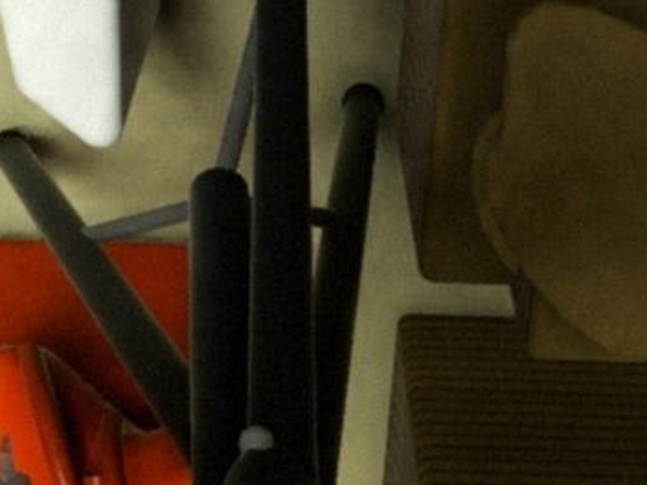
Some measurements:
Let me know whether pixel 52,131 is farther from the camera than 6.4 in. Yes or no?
Yes.
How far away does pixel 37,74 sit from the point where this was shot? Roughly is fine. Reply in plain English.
Pixel 37,74 sits 0.30 m from the camera.
